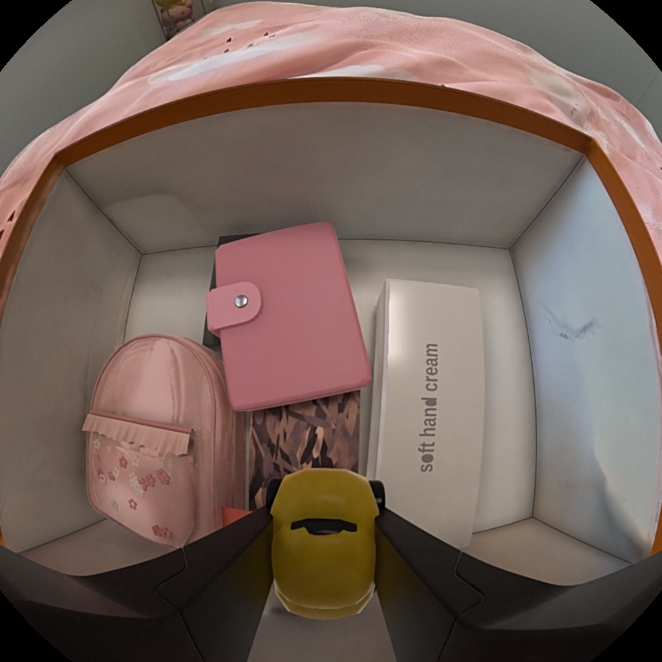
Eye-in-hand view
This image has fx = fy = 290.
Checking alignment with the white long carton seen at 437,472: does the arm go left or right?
Right.

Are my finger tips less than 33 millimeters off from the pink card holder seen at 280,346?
No.

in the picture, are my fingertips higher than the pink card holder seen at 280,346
No.

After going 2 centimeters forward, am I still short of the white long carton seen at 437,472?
Yes.

